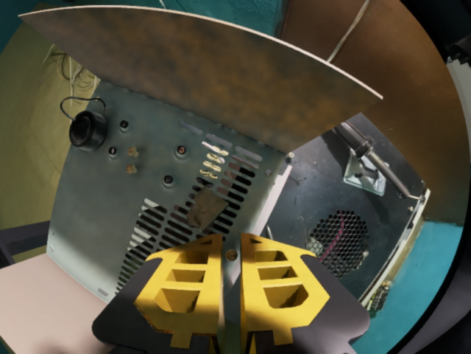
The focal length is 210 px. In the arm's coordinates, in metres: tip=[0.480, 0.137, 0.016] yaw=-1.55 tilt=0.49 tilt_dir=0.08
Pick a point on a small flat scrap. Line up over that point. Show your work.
Small flat scrap: at (205, 213)
Spot straight below the gripper: (232, 230)
Error right in the picture ≈ -0.015 m
Error up in the picture ≈ 0.010 m
Picture right, in the arm's axes = (cos(yaw), sin(yaw)) = (cos(-1.55), sin(-1.55)) = (0.021, -1.000)
Picture up, in the arm's axes = (-sin(yaw), cos(yaw)) = (1.000, 0.021)
Move = error right * picture right + error up * picture up = -0.015 * (0.021, -1.000) + 0.010 * (1.000, 0.021) = (0.010, 0.015) m
Target = tip + move = (0.480, 0.137) + (0.010, 0.015) = (0.490, 0.152) m
Length of the move = sqrt(0.010^2 + 0.015^2) = 0.018 m
Already lined up (within 0.02 m)? 0.018 < 0.02, so yes
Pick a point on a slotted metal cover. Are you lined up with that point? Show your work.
Slotted metal cover: at (88, 218)
Spot straight below the gripper: (232, 230)
Error right in the picture ≈ -0.099 m
Error up in the picture ≈ 0.002 m
Picture right, in the arm's axes = (cos(yaw), sin(yaw)) = (cos(-1.55), sin(-1.55)) = (0.021, -1.000)
Picture up, in the arm's axes = (-sin(yaw), cos(yaw)) = (1.000, 0.021)
Move = error right * picture right + error up * picture up = -0.099 * (0.021, -1.000) + 0.002 * (1.000, 0.021) = (0.000, 0.099) m
Target = tip + move = (0.480, 0.137) + (0.000, 0.099) = (0.480, 0.236) m
Length of the move = sqrt(0.000^2 + 0.099^2) = 0.099 m
Lined up (within 0.02 m)? 0.099 >= 0.02, so no
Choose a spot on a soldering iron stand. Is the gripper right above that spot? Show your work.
Soldering iron stand: at (349, 177)
Spot straight below the gripper: (232, 230)
Error right in the picture ≈ 0.123 m
Error up in the picture ≈ 0.032 m
Picture right, in the arm's axes = (cos(yaw), sin(yaw)) = (cos(-1.55), sin(-1.55)) = (0.021, -1.000)
Picture up, in the arm's axes = (-sin(yaw), cos(yaw)) = (1.000, 0.021)
Move = error right * picture right + error up * picture up = 0.123 * (0.021, -1.000) + 0.032 * (1.000, 0.021) = (0.035, -0.122) m
Target = tip + move = (0.480, 0.137) + (0.035, -0.122) = (0.515, 0.015) m
Length of the move = sqrt(0.035^2 + (-0.122)^2) = 0.127 m
Lined up (within 0.02 m)? 0.127 >= 0.02, so no
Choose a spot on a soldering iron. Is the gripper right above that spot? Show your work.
Soldering iron: at (346, 132)
Spot straight below the gripper: (232, 230)
Error right in the picture ≈ 0.108 m
Error up in the picture ≈ 0.075 m
Picture right, in the arm's axes = (cos(yaw), sin(yaw)) = (cos(-1.55), sin(-1.55)) = (0.021, -1.000)
Picture up, in the arm's axes = (-sin(yaw), cos(yaw)) = (1.000, 0.021)
Move = error right * picture right + error up * picture up = 0.108 * (0.021, -1.000) + 0.075 * (1.000, 0.021) = (0.077, -0.106) m
Target = tip + move = (0.480, 0.137) + (0.077, -0.106) = (0.557, 0.031) m
Length of the move = sqrt(0.077^2 + (-0.106)^2) = 0.131 m
Lined up (within 0.02 m)? 0.131 >= 0.02, so no
